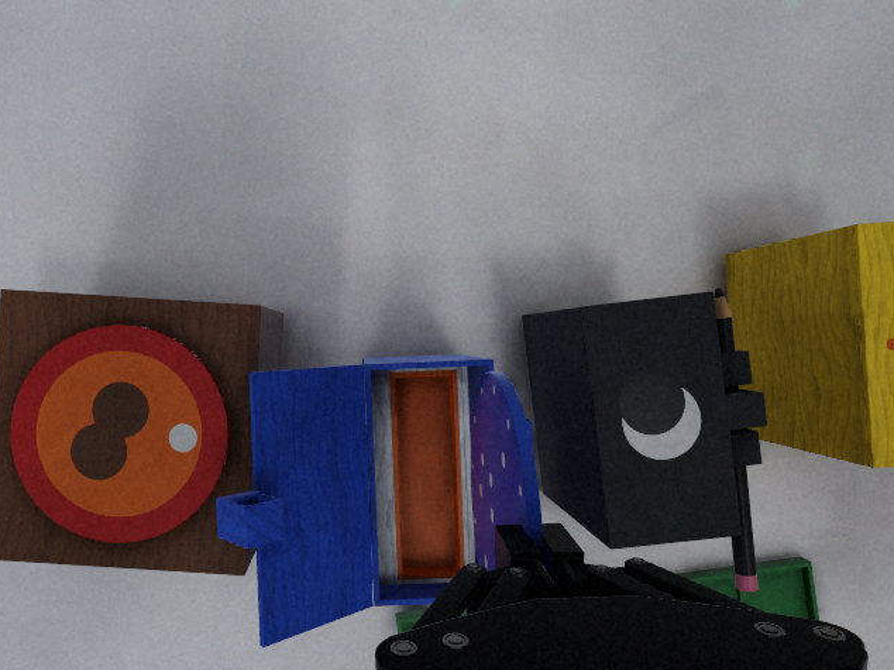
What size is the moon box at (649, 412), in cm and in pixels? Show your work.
Actual size ≈ 10.0 cm
Edges: (636, 300), (665, 542)
Size in the image = √((665 − 636)² + (542 − 300)²) = 244 px
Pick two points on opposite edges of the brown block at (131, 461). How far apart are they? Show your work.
Actual size ≈ 11.6 cm
Edges: (125, 568), (142, 297)
Size in the image = √((142 − 125)² + (568 − 297)²) = 272 px
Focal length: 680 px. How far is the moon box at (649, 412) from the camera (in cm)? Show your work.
Distance from the camera = focal length × actual size / size in the image = 680 × 10.0 / 244 = 27.9 cm
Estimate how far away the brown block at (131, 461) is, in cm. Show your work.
Distance from the camera = focal length × actual size / size in the image = 680 × 11.6 / 272 = 29.0 cm
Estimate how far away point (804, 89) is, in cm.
38.0
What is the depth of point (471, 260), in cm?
38.1
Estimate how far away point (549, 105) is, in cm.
38.1
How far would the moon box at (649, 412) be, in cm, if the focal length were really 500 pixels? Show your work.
Distance from the camera = focal length × actual size / size in the image = 500 × 10.0 / 244 = 20.5 cm
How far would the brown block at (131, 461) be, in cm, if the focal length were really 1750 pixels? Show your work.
Distance from the camera = focal length × actual size / size in the image = 1750 × 11.6 / 272 = 74.6 cm
